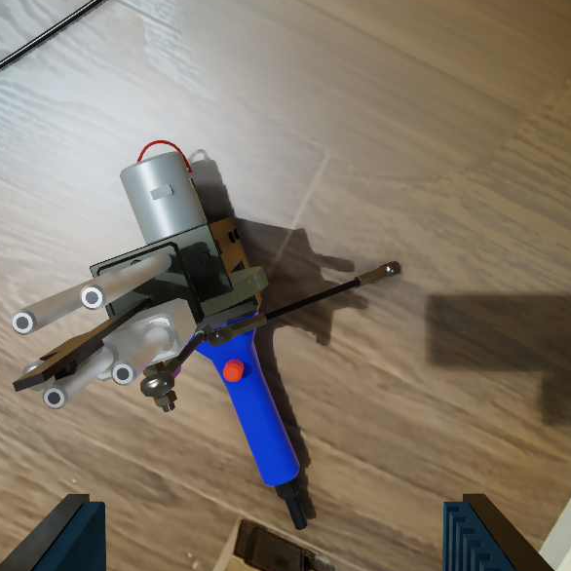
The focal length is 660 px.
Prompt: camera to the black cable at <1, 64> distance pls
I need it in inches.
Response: 17.0 in

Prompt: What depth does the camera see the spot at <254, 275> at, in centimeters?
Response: 34.6 cm

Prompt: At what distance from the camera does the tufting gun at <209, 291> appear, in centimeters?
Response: 31.7 cm

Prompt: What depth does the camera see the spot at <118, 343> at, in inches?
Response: 9.5 in

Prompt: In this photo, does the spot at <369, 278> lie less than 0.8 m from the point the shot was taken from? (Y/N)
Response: Y

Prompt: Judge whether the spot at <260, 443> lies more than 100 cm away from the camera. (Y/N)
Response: N

